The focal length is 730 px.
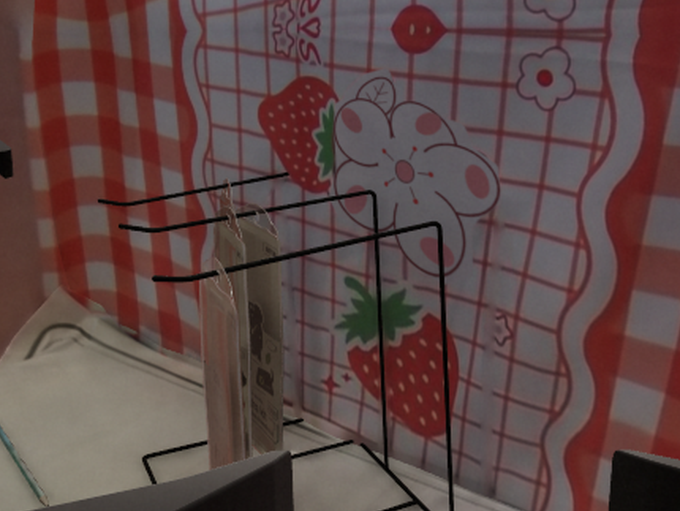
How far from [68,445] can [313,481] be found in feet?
0.87

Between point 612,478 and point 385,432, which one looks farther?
point 385,432

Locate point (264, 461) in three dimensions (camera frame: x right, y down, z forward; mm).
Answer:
(-10, 27, 96)

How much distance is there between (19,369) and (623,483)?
3.092 ft

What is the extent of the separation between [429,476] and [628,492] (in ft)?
2.12

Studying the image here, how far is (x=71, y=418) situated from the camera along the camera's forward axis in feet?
2.72

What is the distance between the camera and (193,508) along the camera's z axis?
6.4 centimetres

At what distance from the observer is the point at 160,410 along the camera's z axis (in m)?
0.85

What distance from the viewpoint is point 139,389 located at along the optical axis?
897mm

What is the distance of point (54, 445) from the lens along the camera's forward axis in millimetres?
777

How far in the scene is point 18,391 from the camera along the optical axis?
2.898 ft

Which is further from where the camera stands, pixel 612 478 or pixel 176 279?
pixel 176 279

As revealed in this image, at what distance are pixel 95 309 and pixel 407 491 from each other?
0.53 meters

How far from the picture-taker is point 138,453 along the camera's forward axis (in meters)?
0.76

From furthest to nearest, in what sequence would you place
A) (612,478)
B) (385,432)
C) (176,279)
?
(385,432) > (176,279) > (612,478)

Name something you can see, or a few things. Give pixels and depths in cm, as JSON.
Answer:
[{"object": "black wire display rack", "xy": [442, 280], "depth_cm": 55.9}, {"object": "flat rectangular packet", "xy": [215, 296], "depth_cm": 47.5}]

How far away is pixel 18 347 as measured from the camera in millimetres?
949

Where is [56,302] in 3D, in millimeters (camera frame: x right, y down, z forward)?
(-372, 64, 992)
